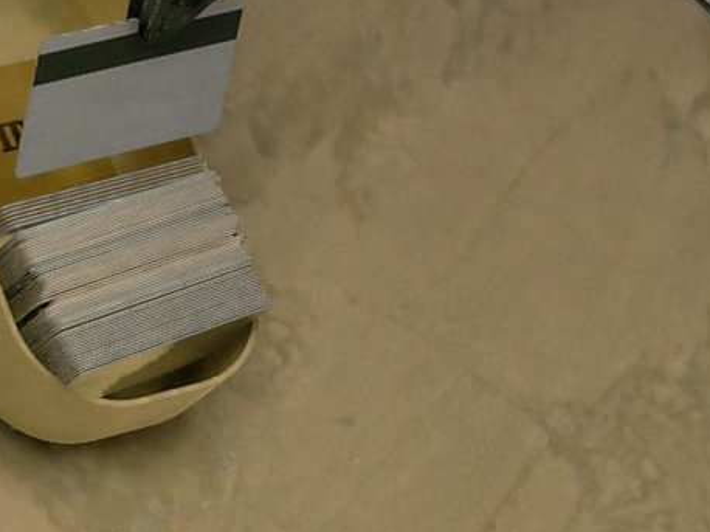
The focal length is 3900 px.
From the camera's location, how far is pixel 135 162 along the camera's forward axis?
1388 millimetres

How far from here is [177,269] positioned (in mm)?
1319

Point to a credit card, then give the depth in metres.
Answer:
(78, 103), 1.286 metres

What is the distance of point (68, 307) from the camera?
4.233ft

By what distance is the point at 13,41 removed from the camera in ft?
4.56

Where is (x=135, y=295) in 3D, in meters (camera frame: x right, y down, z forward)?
(-0.073, 0.010, 1.306)

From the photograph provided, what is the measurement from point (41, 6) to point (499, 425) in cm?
22.9

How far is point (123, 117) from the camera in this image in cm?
130.4

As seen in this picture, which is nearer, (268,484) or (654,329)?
(268,484)

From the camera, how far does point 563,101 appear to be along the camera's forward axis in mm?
1524

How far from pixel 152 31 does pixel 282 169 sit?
0.17 meters

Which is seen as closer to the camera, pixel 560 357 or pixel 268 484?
pixel 268 484

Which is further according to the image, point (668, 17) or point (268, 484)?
point (668, 17)

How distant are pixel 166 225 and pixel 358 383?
0.412ft

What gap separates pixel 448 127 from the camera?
148.7 cm

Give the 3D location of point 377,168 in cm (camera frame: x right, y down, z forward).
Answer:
(0.8, -3.7, 146.1)

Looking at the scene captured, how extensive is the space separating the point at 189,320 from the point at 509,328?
0.19 m

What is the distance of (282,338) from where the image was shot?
4.611 feet
